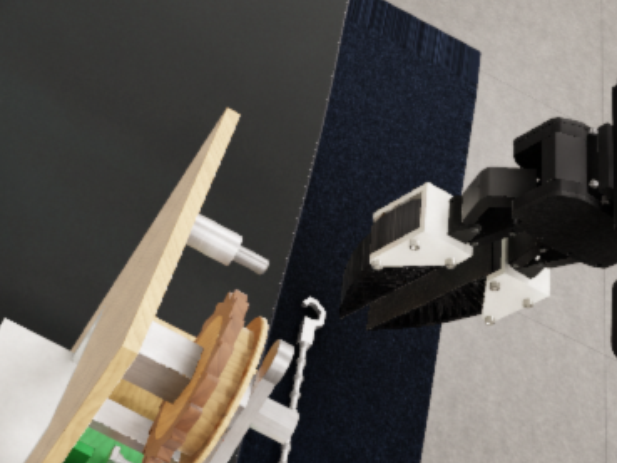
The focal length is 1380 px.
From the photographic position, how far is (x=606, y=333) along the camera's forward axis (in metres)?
2.43

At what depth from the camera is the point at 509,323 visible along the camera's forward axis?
2322 millimetres

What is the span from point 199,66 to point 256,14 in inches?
4.45

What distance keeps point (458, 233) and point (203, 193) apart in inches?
8.70

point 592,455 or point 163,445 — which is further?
point 592,455

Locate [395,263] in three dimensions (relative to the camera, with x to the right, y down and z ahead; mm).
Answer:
(55, 20, 867)

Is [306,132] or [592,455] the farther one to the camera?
[592,455]

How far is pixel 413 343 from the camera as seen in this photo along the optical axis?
44.38 inches

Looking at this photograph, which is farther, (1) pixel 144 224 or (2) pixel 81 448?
(1) pixel 144 224

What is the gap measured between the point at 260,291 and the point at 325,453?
0.463 ft

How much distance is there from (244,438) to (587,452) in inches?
52.83

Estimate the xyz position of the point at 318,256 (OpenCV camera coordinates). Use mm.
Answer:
(8, 21, 1137)

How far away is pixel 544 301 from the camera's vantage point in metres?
2.40

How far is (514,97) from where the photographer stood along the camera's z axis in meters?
2.75

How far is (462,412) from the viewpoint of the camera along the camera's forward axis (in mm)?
2144

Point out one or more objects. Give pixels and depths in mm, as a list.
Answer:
- wheel (218, 375): 653 mm
- chain (308, 331): 1069 mm

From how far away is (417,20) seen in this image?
1420 mm

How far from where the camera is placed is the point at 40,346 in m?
0.83
